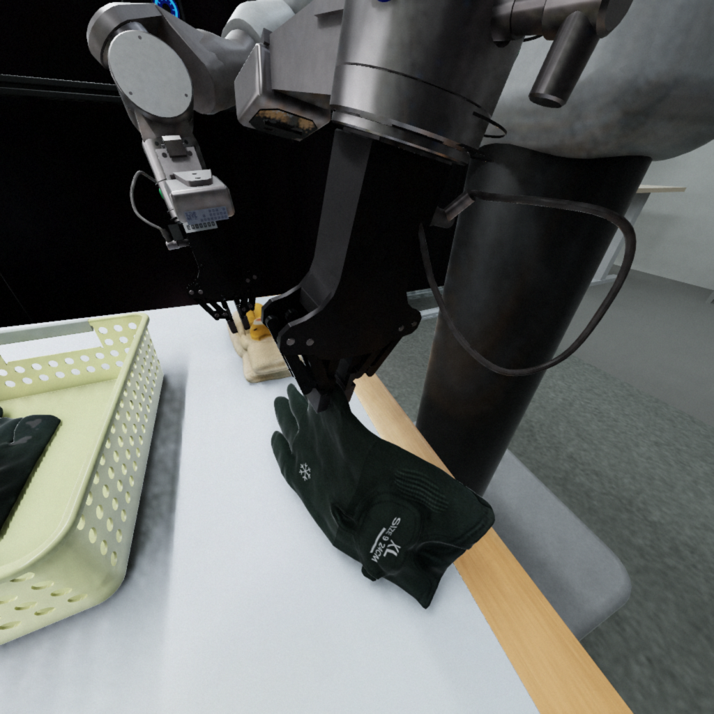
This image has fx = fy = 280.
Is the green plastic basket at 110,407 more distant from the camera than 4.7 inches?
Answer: Yes.
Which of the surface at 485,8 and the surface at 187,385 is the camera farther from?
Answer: The surface at 187,385 is the more distant one.
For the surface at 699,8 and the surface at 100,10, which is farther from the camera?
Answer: The surface at 100,10, I'd say.
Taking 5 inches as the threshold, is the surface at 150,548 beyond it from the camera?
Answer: Yes.
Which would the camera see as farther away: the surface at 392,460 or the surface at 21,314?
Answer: That's the surface at 21,314.
